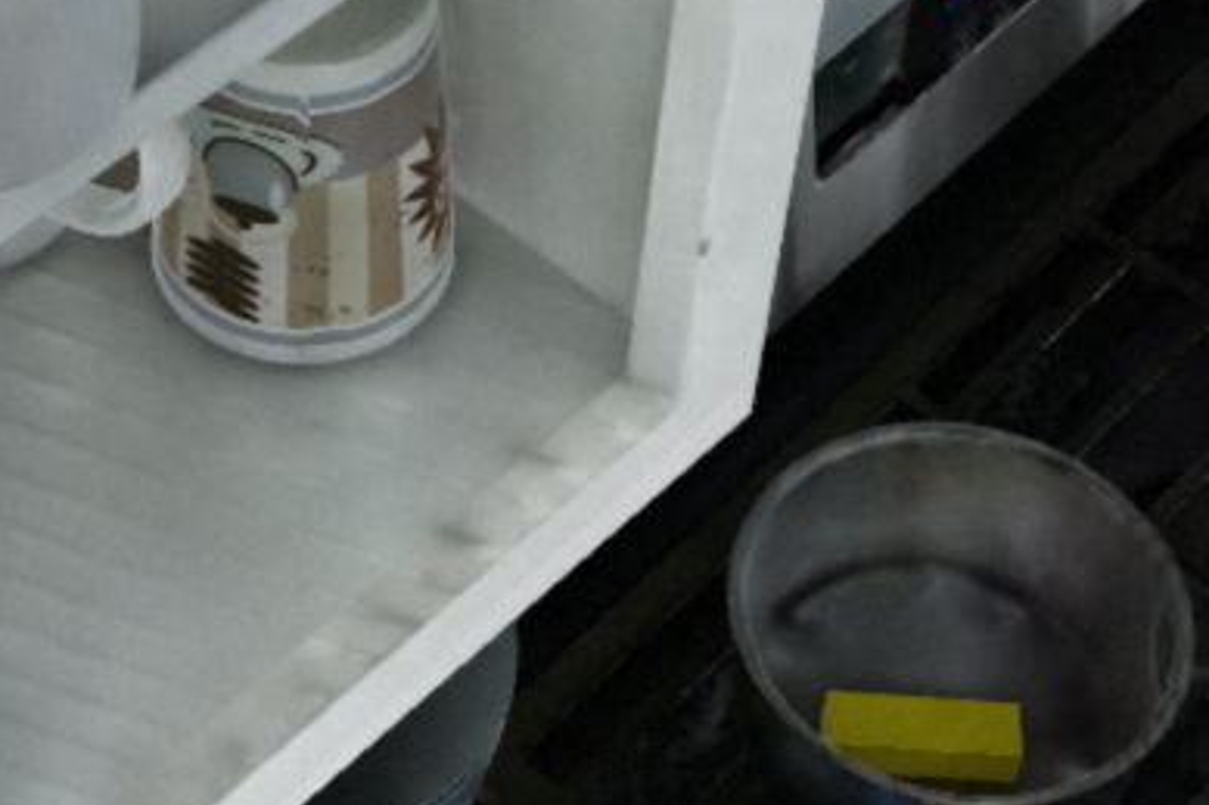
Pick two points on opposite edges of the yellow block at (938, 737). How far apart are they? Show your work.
Real size ≈ 8.5 cm
Edges: (821, 730), (1021, 743)
Size in pixels = √((1021 - 821)² + (743 - 730)²) = 200 px
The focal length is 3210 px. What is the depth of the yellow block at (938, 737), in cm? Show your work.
Distance = focal length · real size / size in pixels = 3210 · 8.5 / 200 = 136.4 cm
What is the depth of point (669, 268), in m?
0.878
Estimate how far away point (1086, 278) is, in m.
1.628
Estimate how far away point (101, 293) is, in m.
0.936
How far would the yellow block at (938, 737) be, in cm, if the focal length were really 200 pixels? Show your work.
Distance = focal length · real size / size in pixels = 200 · 8.5 / 200 = 8.5 cm
